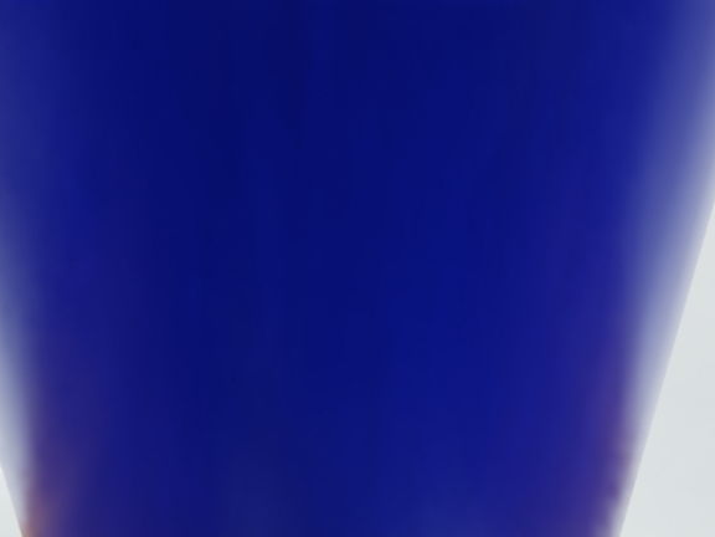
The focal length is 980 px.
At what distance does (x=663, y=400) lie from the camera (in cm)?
77.6

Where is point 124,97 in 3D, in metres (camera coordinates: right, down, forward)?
(-0.008, -0.006, 0.032)

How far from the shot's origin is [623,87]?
0.035 meters

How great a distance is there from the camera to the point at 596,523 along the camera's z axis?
0.055 m

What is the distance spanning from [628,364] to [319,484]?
0.052 ft

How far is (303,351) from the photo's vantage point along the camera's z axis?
0.125 feet

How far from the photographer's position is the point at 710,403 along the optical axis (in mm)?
765

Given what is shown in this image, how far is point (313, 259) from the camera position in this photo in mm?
35

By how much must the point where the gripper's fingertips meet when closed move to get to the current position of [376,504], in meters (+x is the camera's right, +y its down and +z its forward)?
(-0.001, -0.019, -0.049)

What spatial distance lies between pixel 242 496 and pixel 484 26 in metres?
0.024

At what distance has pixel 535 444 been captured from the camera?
0.148ft

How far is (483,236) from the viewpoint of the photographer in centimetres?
3.6

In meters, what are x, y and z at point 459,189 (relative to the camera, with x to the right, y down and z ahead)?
(0.004, -0.003, 0.034)

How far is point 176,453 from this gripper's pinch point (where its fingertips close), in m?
0.056

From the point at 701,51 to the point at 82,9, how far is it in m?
0.022

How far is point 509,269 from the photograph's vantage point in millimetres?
38

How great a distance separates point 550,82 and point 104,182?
1.6cm

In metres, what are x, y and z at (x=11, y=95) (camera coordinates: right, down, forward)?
(-0.012, -0.006, 0.034)

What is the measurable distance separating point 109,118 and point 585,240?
19 millimetres
